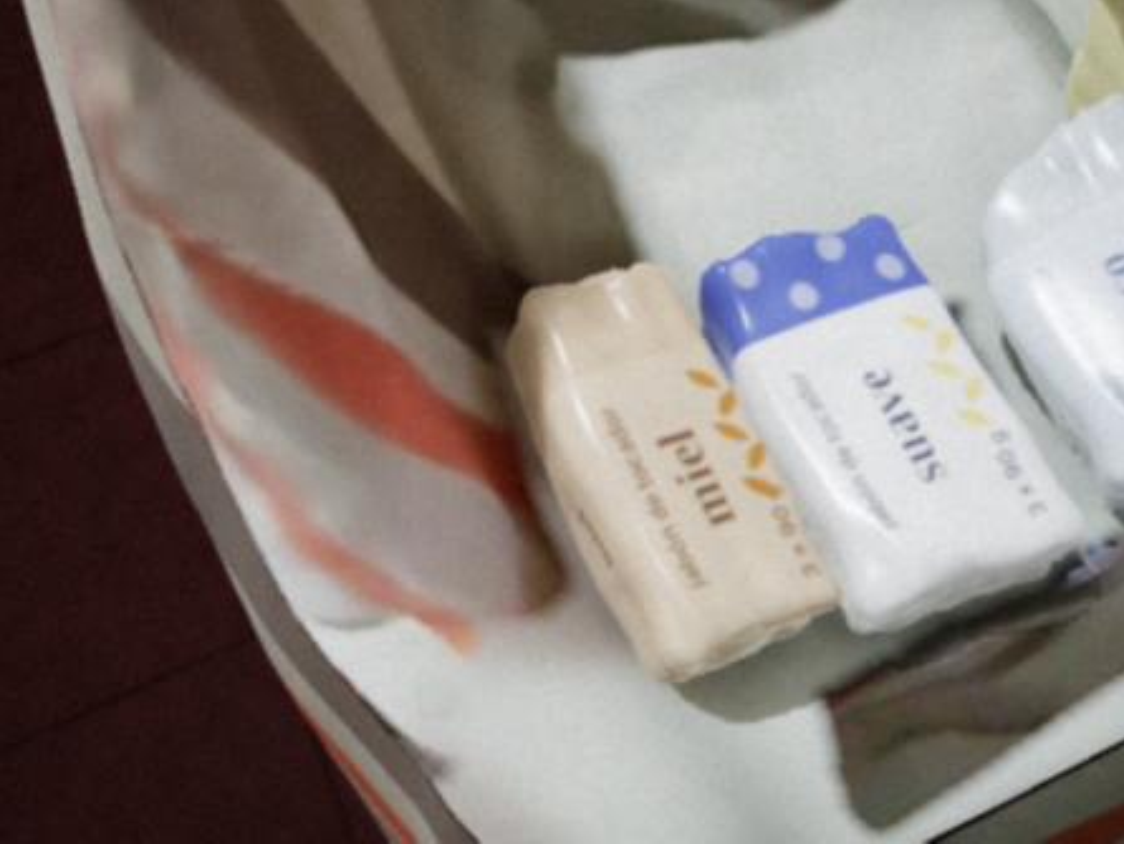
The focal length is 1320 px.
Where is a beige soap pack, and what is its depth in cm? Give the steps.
Location: (670, 415)
Edges: (568, 285), (752, 654)
Apparent size = √((752 − 568)² + (654 − 285)²) = 412 px
Actual size ≈ 9.1 cm
Depth = focal length × actual size ÷ apparent size = 1320 × 9.1 ÷ 412 = 29.2 cm
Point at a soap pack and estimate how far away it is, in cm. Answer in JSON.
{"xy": [1097, 314], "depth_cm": 31.1}
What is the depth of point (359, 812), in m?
0.84
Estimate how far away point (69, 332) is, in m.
1.04
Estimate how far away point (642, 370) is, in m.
0.30
